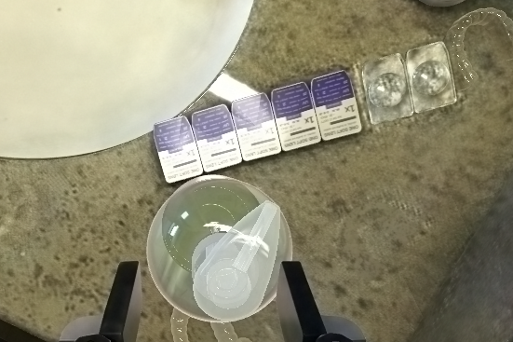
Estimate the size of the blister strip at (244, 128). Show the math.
Actual span ~ 14.7 cm
Opposite edges: (158, 152), (355, 99)
Span in pixels = sqrt((355 - 158)**2 + (152 - 99)**2) = 204 px
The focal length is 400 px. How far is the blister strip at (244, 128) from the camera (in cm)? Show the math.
Distance from the camera = focal length * actual span / span in pixels = 400 * 14.7 / 204 = 28.8 cm
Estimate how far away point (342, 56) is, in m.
0.29
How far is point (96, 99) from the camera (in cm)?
40.2
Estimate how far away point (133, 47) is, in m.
0.41
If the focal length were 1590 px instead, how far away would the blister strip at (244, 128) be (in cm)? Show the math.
Distance from the camera = focal length * actual span / span in pixels = 1590 * 14.7 / 204 = 114.6 cm
